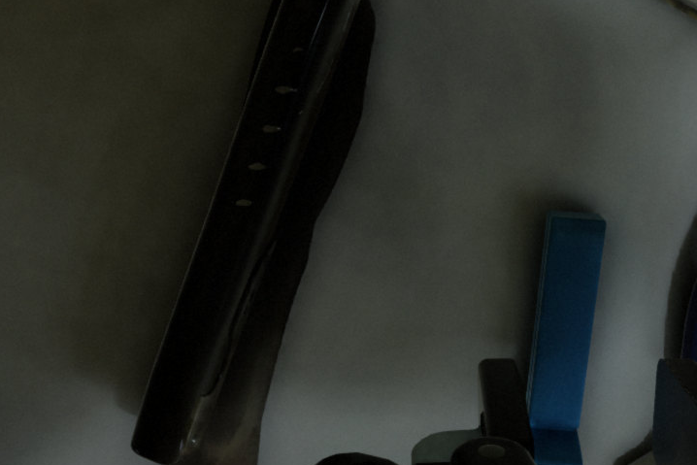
Which way is point (352,394) from the fingertips, left or right, and how far, in cm?
5.0 cm left
quick check: point (340,43) left or right of the tool tip
left
In the wrist-mounted camera's frame, is an up or a down shift needed to point at point (340,43)?
up
